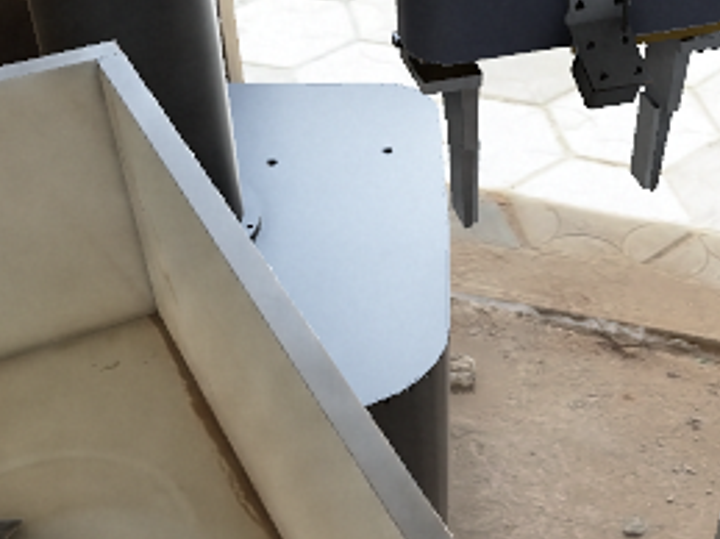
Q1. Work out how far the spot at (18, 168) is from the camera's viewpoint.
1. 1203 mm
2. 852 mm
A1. 2

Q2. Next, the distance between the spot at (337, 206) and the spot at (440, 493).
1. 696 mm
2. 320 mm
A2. 2

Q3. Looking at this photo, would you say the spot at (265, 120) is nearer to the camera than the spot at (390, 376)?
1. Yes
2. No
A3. 2

